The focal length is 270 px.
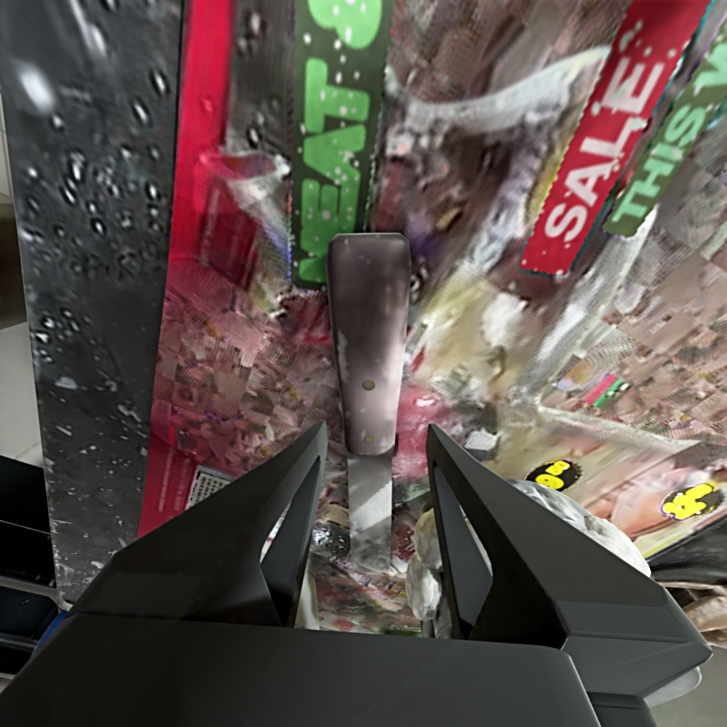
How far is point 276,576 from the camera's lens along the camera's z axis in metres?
0.08

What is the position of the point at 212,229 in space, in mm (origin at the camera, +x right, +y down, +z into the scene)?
(-49, -43, 86)

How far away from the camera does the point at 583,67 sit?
6.5 cm

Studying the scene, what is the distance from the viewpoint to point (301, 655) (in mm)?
33

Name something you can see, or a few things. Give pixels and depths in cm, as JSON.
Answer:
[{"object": "knife", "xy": [371, 274], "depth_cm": 7.7}]

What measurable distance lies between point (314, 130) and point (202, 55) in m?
0.03

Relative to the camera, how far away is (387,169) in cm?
7.6

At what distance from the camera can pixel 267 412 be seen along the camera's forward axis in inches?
4.83

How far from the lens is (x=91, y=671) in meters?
0.03

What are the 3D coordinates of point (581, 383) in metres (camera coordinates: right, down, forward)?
(0.089, 0.008, 0.108)

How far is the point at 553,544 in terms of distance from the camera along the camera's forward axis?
4.7cm

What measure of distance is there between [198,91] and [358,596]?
295 mm

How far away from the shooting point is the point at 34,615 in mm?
468

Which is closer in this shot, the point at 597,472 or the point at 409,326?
the point at 409,326

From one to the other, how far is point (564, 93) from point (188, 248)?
116 mm

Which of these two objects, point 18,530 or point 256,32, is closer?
point 256,32

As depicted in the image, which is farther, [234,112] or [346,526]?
[346,526]
